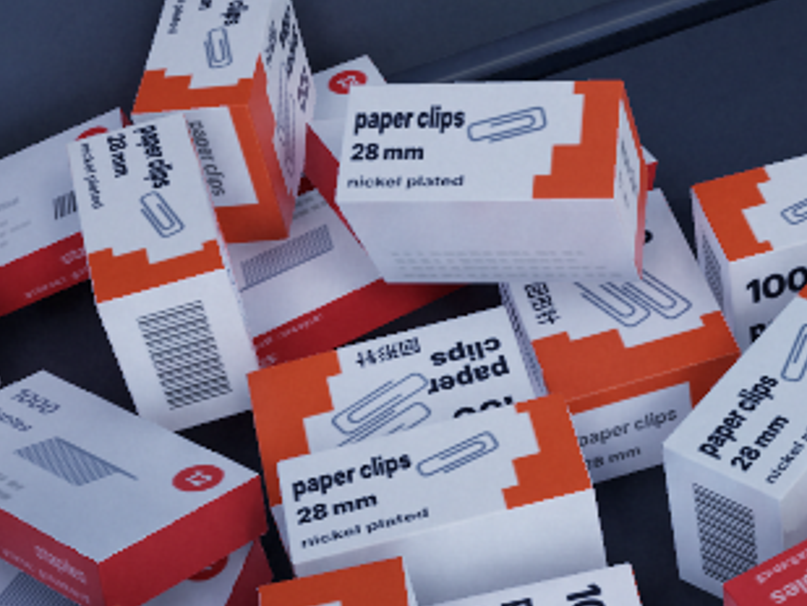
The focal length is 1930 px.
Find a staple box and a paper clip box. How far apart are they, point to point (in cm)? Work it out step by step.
Staple box: at (56, 447), depth ≈ 36.2 cm
Paper clip box: at (155, 199), depth ≈ 37.1 cm
Difference in the image plane ≈ 5.0 cm
Depth difference = 37.1 − 36.2 = 0.9 cm
Straight-line distance = √(difference in the image plane² + depth difference²) = √(5.0² + 0.9²) = 5.1 cm
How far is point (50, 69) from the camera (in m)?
0.436
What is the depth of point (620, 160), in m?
0.348
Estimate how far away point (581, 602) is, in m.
0.322
